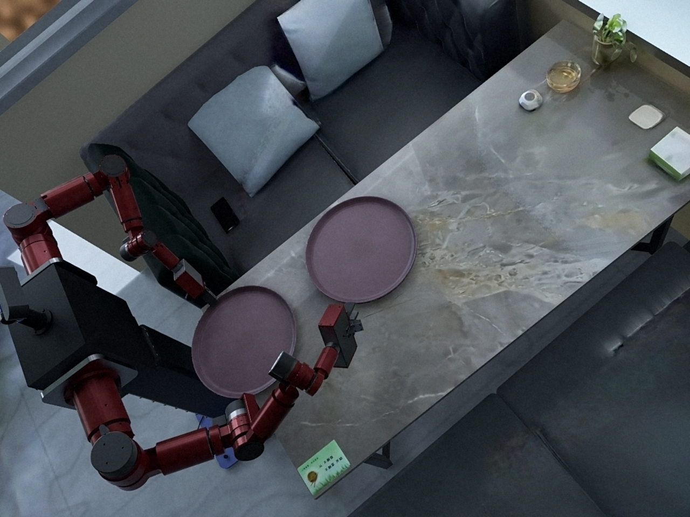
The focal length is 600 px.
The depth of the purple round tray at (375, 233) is 184 centimeters.
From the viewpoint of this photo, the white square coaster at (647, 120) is 171 centimeters away.
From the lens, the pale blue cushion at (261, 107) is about 235 centimeters away.
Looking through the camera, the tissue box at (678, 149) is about 162 centimeters away.
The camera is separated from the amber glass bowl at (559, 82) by 184 centimeters.
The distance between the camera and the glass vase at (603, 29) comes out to 173 centimeters.
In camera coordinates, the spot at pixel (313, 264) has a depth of 186 centimeters.
